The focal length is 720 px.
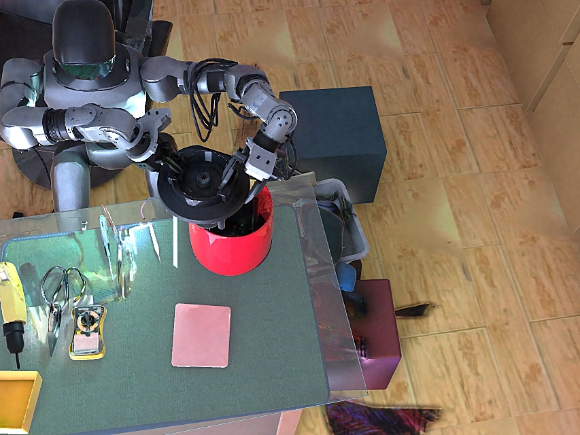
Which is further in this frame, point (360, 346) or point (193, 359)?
point (360, 346)

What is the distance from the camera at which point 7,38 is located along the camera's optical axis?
236.4 cm

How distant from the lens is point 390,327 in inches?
85.26

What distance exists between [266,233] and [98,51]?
54.4 cm

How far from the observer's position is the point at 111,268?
66.58 inches

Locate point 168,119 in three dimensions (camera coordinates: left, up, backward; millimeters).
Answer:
(230, 186, -1372)

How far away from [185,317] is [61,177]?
1.627 feet

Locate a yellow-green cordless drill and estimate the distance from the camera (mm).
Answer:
(3, 274), 1607 mm

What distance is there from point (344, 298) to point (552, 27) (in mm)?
1283

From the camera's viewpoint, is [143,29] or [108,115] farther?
[143,29]

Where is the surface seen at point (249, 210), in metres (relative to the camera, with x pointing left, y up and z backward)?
(0.096, 0.017, -1.702)

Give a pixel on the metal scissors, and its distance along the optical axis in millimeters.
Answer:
(52,338), 1593 millimeters

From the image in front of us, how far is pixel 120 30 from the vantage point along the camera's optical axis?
7.553 feet

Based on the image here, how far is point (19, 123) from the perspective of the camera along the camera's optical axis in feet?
4.19

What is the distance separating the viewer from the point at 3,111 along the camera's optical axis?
4.375 feet

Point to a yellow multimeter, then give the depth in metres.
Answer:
(82,317), 1.609 metres

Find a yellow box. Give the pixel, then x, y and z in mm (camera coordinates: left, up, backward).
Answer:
(15,407), at (579, -400, -1514)

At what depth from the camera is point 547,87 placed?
2.78 meters

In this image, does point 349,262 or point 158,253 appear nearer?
point 158,253

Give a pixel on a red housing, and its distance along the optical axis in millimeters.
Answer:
(247, 251), 1598 millimeters

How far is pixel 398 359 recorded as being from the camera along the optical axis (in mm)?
2137

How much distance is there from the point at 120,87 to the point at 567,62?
1696 mm
